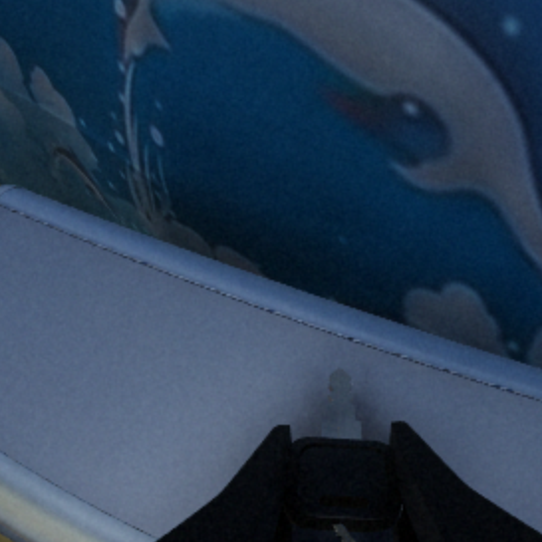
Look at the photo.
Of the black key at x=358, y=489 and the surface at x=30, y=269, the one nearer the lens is the black key at x=358, y=489.
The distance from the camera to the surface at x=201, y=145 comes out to 0.210m.
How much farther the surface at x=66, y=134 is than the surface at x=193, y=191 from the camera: 0.066m.
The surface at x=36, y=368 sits 0.136m from the camera.
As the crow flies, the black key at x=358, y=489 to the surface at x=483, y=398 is 0.054m.
